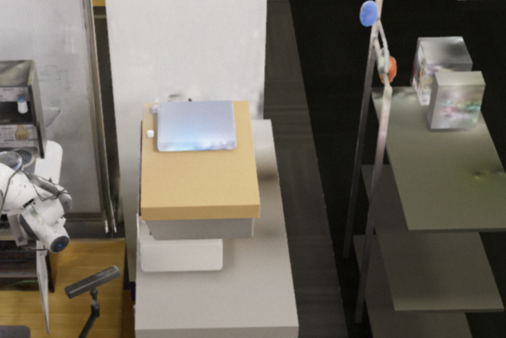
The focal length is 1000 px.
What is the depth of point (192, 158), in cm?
292.1
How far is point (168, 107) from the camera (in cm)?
304.8
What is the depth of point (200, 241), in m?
2.887
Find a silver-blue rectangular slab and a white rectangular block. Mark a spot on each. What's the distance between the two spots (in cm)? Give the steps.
Silver-blue rectangular slab: pixel (194, 129), depth ~ 296.3 cm
White rectangular block: pixel (181, 259), depth ~ 292.4 cm
Difference in the image plane ~ 38.3 cm
Depth difference = 296.3 - 292.4 = 3.9 cm
Distance = sqrt(difference in the image plane**2 + depth difference**2) = sqrt(38.3**2 + 3.9**2) = 38.5 cm
